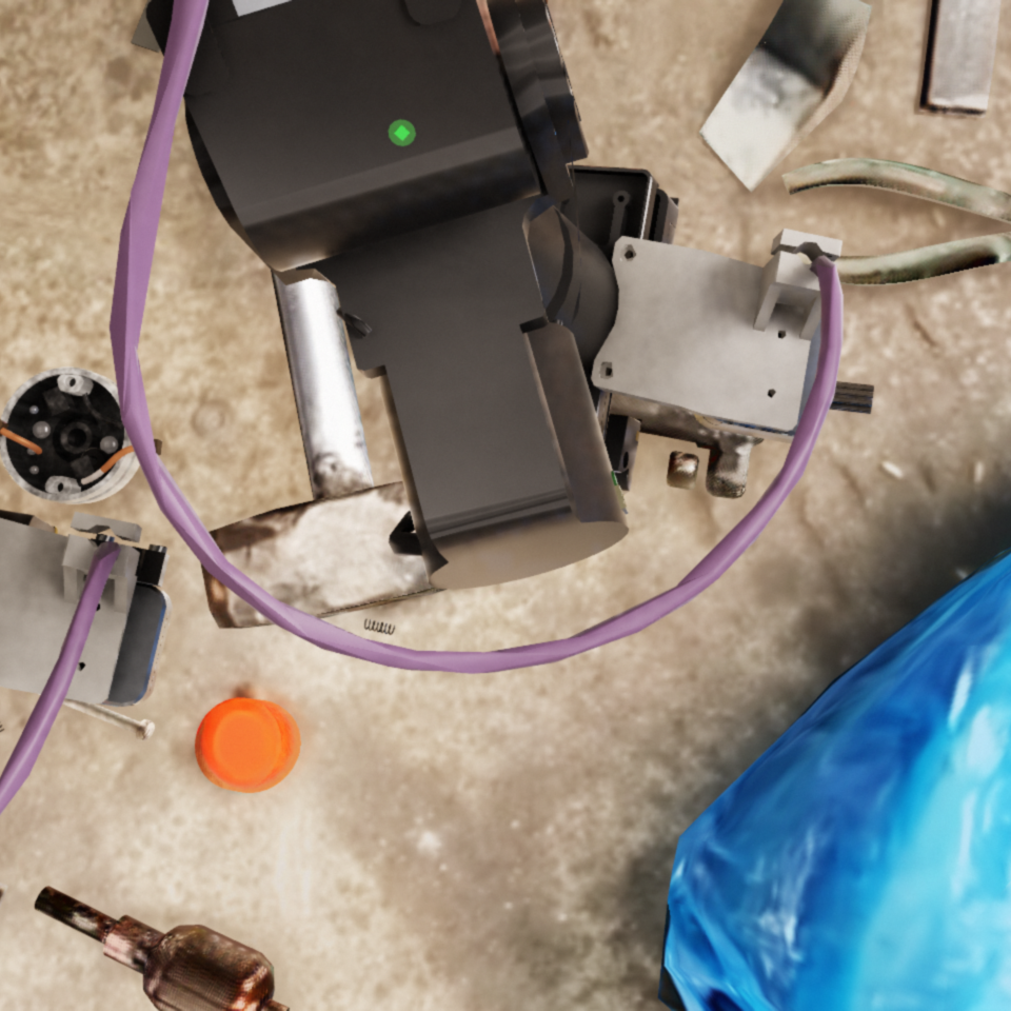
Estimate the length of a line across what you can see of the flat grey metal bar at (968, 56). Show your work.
Actual size ≈ 2.8 cm
Opposite edges: (926, 51), (993, 60)
Size in the image = √((993 − 926)² + (60 − 51)²) = 68 px
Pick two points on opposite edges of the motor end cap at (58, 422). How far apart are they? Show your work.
Actual size ≈ 5.6 cm
Opposite edges: (32, 377), (103, 499)
Size in the image = √((103 − 32)² + (499 − 377)²) = 141 px
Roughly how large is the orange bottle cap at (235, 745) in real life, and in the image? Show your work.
Actual size ≈ 4.1 cm
Opposite edges: (195, 745), (300, 745)
Size in the image = 300 − 195 = 105 px
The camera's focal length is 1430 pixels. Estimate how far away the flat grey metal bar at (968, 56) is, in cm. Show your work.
Depth = focal length × actual size / size in the image = 1430 × 2.8 / 68 = 58.9 cm
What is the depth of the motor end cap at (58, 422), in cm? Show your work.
Depth = focal length × actual size / size in the image = 1430 × 5.6 / 141 = 56.8 cm
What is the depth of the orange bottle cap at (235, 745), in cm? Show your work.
Depth = focal length × actual size / size in the image = 1430 × 4.1 / 105 = 55.8 cm
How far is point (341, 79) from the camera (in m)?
0.31
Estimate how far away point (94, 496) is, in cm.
57.6
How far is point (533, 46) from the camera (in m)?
0.32
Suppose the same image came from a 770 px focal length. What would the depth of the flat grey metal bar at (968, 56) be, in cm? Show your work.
Depth = focal length × actual size / size in the image = 770 × 2.8 / 68 = 31.7 cm
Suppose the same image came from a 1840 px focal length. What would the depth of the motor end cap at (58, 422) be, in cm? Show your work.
Depth = focal length × actual size / size in the image = 1840 × 5.6 / 141 = 73.1 cm
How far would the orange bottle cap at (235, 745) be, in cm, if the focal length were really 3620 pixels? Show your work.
Depth = focal length × actual size / size in the image = 3620 × 4.1 / 105 = 141.4 cm
